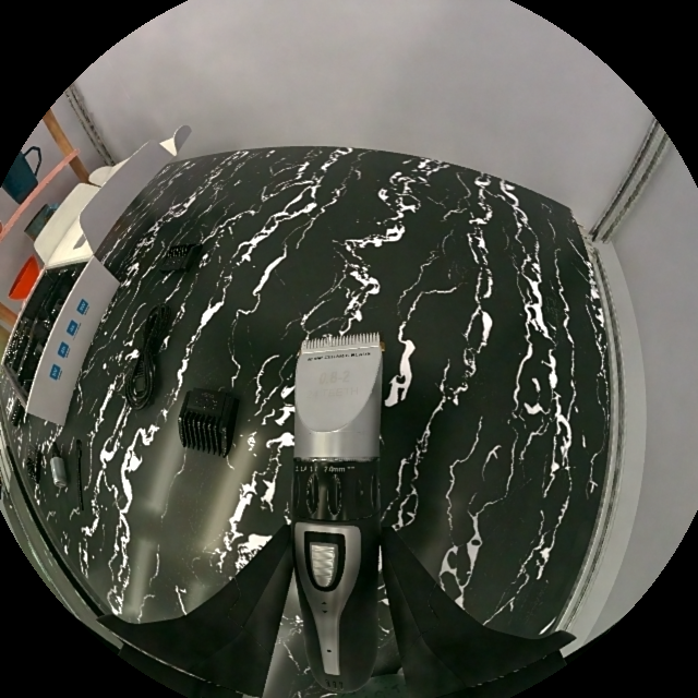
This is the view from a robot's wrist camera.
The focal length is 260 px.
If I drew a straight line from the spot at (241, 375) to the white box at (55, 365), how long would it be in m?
~0.260 m.
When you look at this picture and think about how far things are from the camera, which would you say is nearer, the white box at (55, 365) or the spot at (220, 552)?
The spot at (220, 552).
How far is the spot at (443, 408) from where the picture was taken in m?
~0.174 m.
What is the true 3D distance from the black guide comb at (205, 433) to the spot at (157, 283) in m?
~0.204 m.
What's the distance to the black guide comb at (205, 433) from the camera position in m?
~0.164 m.
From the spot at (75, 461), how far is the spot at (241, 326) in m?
~0.266 m.
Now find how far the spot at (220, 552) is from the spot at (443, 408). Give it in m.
~0.195 m.
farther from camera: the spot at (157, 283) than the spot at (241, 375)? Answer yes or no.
Yes.
